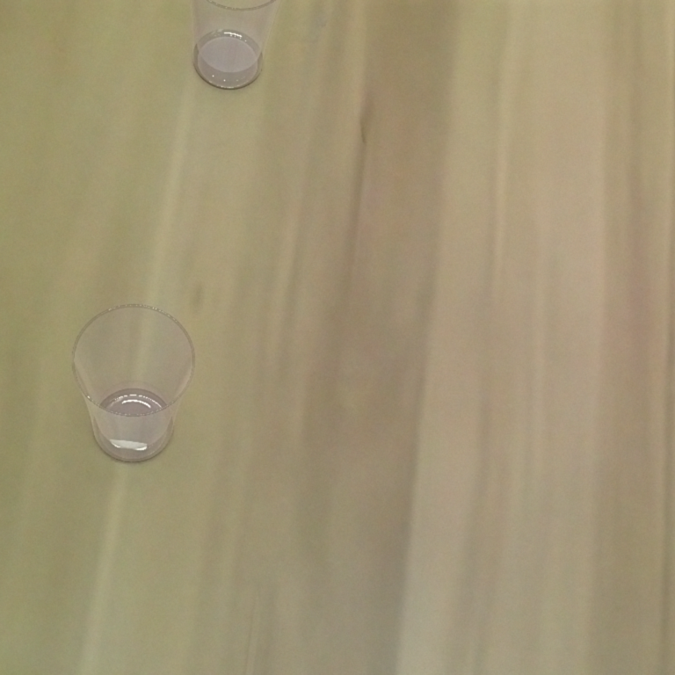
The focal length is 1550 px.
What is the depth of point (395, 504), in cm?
48.0
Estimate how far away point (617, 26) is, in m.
0.57
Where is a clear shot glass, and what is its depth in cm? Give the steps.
Position in the image: (125, 378)
Edges: (84, 399), (195, 361)
Size in pixels = sqrt((195 - 84)**2 + (399 - 361)**2) = 117 px
True size ~ 3.2 cm
Depth = focal length * true size / size in pixels = 1550 * 3.2 / 117 = 42.4 cm
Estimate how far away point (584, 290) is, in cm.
52.3
